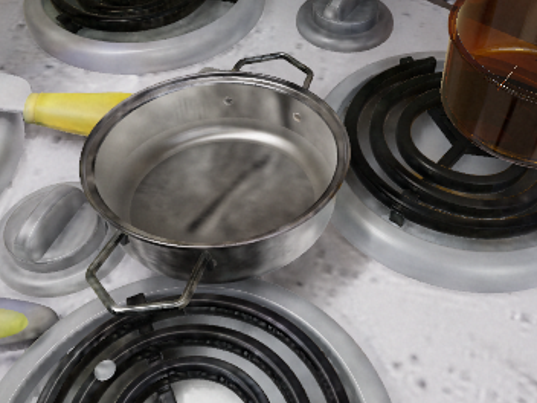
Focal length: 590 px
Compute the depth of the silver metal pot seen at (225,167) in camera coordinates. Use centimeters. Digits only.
25.0

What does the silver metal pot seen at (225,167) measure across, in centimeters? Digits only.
9.4

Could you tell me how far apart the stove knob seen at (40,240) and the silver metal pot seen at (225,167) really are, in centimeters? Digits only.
7.7

